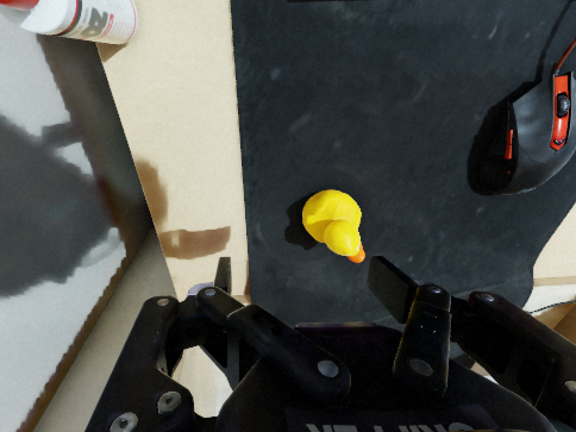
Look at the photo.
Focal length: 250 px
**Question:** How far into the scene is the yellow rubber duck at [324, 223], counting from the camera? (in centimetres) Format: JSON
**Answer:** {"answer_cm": 28.8}

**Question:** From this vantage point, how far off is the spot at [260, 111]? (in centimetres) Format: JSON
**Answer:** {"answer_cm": 24.4}

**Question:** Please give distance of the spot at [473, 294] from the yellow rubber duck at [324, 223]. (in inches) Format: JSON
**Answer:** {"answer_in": 6.8}

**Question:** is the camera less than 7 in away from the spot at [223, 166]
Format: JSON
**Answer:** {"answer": false}

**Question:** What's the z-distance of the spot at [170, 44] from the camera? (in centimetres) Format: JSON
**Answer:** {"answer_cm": 20.7}

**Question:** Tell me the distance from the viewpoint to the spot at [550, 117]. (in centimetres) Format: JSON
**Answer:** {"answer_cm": 26.5}

